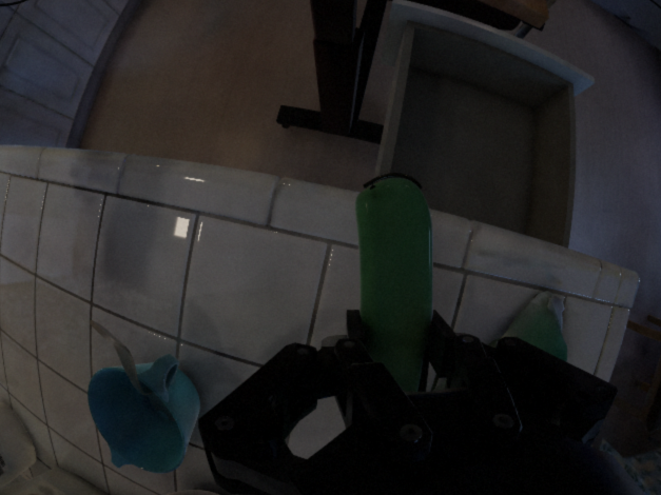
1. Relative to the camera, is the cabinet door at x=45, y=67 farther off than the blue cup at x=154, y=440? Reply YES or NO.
YES
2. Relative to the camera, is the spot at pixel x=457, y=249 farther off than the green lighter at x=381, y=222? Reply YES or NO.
YES
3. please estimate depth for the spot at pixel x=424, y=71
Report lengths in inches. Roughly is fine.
16 inches, roughly.
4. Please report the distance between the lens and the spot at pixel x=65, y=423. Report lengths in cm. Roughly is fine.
That's 25 centimetres.
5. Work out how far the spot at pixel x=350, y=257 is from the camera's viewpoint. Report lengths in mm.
Close to 235 millimetres.
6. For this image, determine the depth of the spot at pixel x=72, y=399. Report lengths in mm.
Looks like 249 millimetres.
